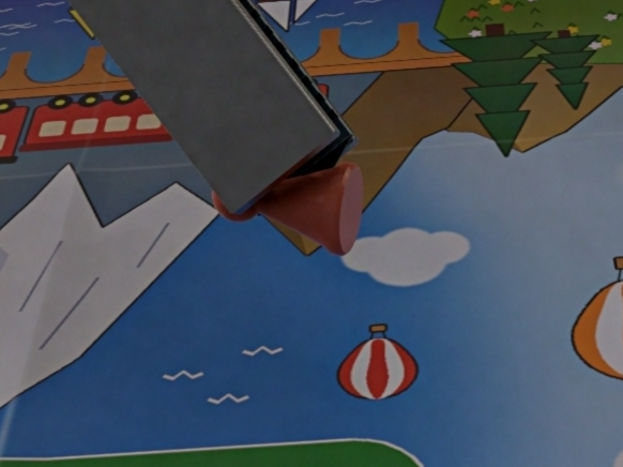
Which of pixel (131, 367) and pixel (143, 161) is the camera farther from?
Comparing pixel (143, 161) and pixel (131, 367), the more distant object is pixel (143, 161).
How much distance separates the camera from pixel (517, 446)? Round it.
Pixel (517, 446) appears at a camera distance of 0.31 metres.
Pixel (413, 11): less than 0.6 metres from camera? (Y/N)
Y
Tell me how far into the scene pixel (302, 309) sits, measured from the camera. Round it.
From where the picture was taken, pixel (302, 309) is about 0.35 metres away.
Let me know the depth of pixel (351, 310). Round it.
From the viewpoint of this photo, pixel (351, 310) is 0.35 metres away.
What's the z-distance of pixel (533, 179) from the camera? Round it.
In camera coordinates, pixel (533, 179) has a depth of 0.38 metres.
Please give distance of pixel (302, 309) from pixel (351, 310). Round it.
The segment joining pixel (302, 309) and pixel (351, 310) has a length of 0.01 metres.
